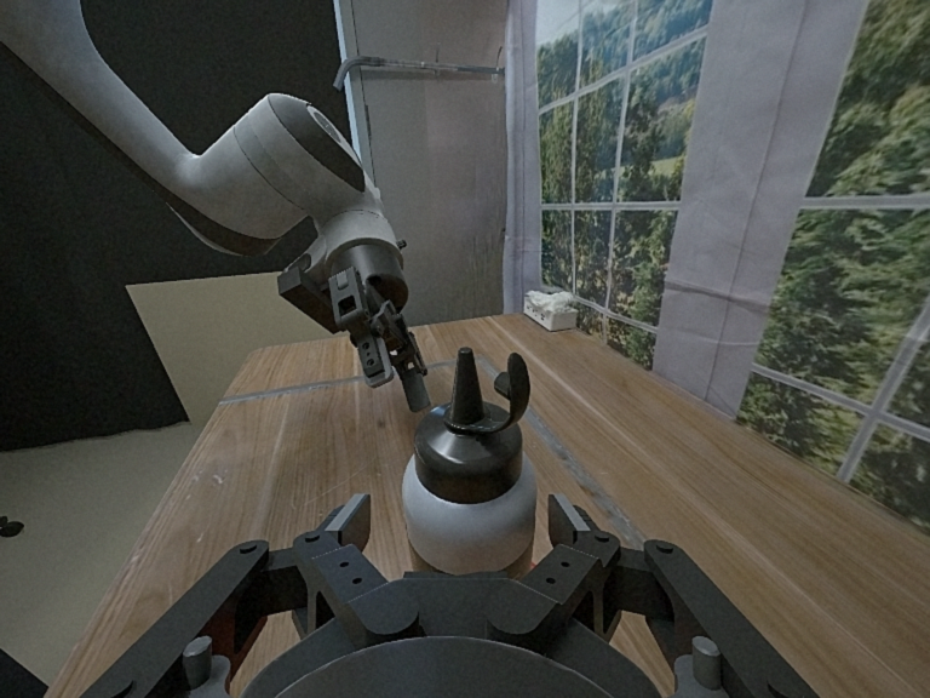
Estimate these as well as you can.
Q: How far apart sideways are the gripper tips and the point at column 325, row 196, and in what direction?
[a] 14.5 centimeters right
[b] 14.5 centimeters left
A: b
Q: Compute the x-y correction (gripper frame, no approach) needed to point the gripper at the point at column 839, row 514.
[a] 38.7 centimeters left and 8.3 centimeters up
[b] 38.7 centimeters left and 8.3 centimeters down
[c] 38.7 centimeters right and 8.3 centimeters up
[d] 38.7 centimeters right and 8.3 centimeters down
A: d
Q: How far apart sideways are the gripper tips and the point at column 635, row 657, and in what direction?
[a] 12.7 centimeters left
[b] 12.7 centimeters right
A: b
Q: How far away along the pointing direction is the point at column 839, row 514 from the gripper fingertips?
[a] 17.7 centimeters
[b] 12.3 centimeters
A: a
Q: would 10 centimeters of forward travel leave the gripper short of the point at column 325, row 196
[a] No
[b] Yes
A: b
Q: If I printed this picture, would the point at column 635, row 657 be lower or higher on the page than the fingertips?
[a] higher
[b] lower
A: b
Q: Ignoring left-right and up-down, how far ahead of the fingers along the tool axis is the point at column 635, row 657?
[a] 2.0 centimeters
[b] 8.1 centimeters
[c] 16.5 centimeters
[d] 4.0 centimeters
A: b
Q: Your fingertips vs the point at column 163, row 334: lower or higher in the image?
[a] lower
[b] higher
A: a
